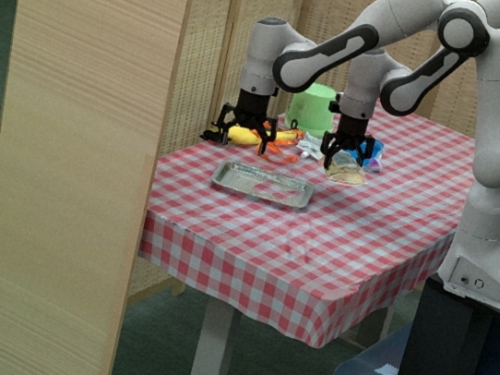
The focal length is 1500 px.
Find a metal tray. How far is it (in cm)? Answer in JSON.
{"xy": [231, 181], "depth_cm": 389.2}
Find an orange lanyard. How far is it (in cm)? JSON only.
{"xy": [281, 141], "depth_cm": 421.9}
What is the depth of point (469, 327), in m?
3.596
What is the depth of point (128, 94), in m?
3.527
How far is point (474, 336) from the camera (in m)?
3.657
